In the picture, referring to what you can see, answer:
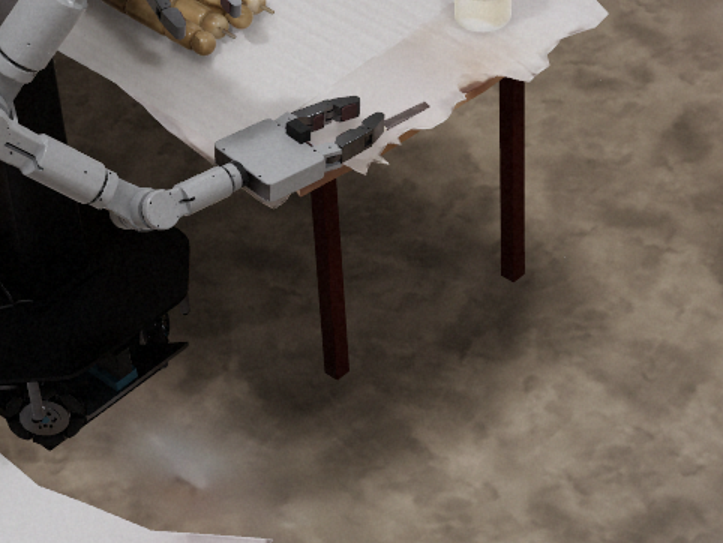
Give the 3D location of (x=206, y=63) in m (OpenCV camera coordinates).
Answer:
(-0.282, -0.377, 4.353)

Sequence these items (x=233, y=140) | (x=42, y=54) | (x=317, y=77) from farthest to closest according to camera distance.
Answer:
(x=317, y=77) → (x=233, y=140) → (x=42, y=54)

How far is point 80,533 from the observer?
4441mm

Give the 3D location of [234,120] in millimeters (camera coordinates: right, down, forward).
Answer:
(-224, -266, 4228)

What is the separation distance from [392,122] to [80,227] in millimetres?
691

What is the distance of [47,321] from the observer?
14.785 feet

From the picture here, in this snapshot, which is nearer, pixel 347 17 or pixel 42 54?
pixel 42 54

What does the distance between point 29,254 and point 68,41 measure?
401mm

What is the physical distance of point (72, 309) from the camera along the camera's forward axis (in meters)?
4.528

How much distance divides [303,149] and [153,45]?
0.509m

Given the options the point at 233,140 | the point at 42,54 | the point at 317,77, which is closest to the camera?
the point at 42,54

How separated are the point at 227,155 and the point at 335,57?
1.390ft

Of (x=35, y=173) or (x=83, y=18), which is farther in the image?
(x=83, y=18)

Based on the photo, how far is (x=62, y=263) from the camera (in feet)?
14.866

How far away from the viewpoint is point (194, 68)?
4.345m

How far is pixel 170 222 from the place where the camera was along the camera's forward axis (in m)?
3.920

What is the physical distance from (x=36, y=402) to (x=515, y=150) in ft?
3.436

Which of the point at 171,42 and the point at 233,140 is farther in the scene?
the point at 171,42

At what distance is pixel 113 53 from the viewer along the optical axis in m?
4.389

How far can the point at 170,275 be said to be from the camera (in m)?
4.586

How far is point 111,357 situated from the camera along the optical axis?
449.5 centimetres

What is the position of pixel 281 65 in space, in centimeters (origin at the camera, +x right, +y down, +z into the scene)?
(-14.5, -37.3, 433.9)

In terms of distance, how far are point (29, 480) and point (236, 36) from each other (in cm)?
94.0
